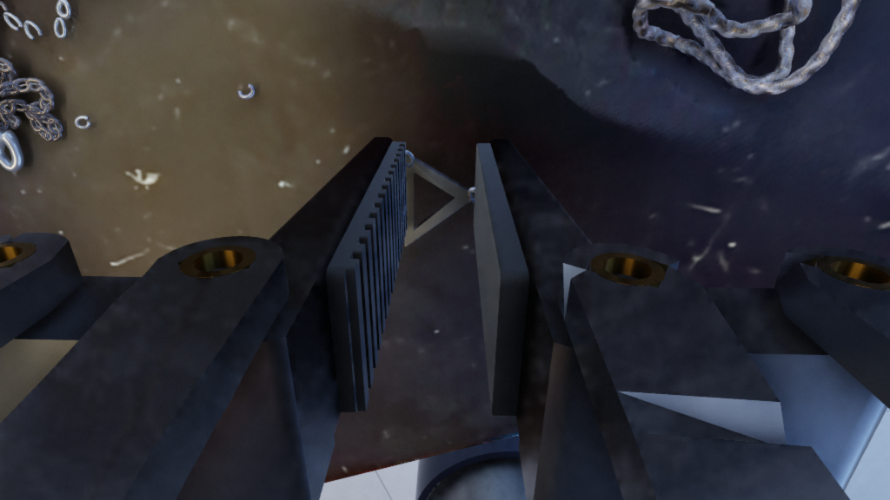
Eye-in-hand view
**Question:** how far forward along the approach axis is the silver rope chain at (733, 76) relative to the finger tips
Reply in plain English.
**Answer:** About 1.3 centimeters, forward only.

**Question:** In the camera on the hand, the silver rope chain at (733, 76) is how much up or down from the gripper center line? Reply in plain English.
**Answer:** Target offset 2.3 centimeters up.

**Question:** which way to nudge the arm for the silver rope chain at (733, 76), left or right
Reply in plain English.
**Answer:** The silver rope chain at (733, 76)? right.

**Question:** I need to center on the bunched chain at (32, 112). Shift left or right? Reply in plain English.
**Answer:** From what I can see, left.

